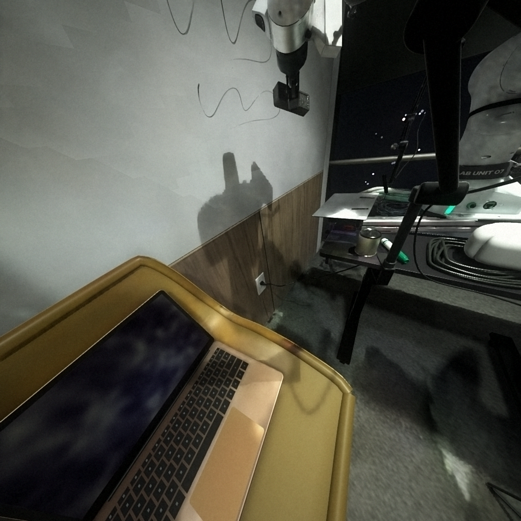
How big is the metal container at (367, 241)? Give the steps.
Actual size ~ 8.8 cm
Edges: (363, 256), (372, 228)
Size in pixels = sqrt((372 - 363)**2 + (256 - 228)**2) = 29 px
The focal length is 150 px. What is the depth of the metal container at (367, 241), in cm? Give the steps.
Depth = focal length * actual size / size in pixels = 150 * 8.8 / 29 = 45.5 cm
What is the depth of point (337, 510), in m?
0.21
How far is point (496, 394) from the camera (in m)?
0.78
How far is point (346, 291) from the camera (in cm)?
137.9
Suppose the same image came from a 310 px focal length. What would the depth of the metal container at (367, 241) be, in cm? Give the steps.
Depth = focal length * actual size / size in pixels = 310 * 8.8 / 29 = 94.1 cm
